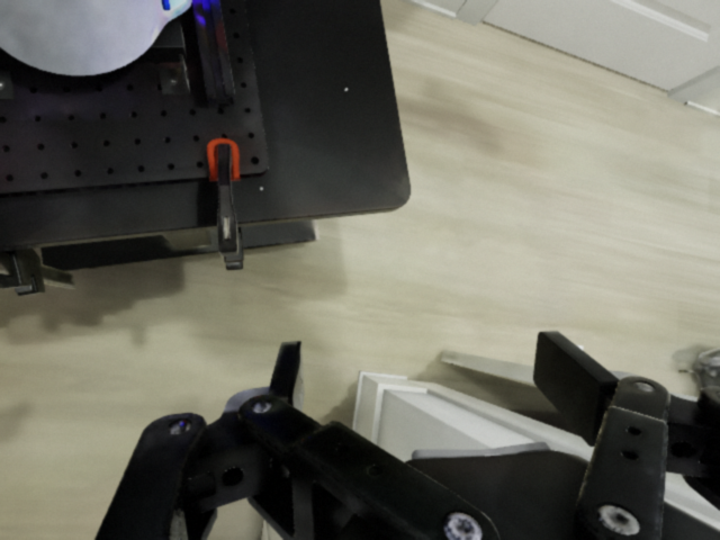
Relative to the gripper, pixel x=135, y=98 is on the left.
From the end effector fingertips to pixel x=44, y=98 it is forty centimetres.
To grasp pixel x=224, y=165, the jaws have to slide left.
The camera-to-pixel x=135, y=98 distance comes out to thirty-nine centimetres.
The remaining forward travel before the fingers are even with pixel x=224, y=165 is twenty-five centimetres.
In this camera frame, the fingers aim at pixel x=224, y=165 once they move up.
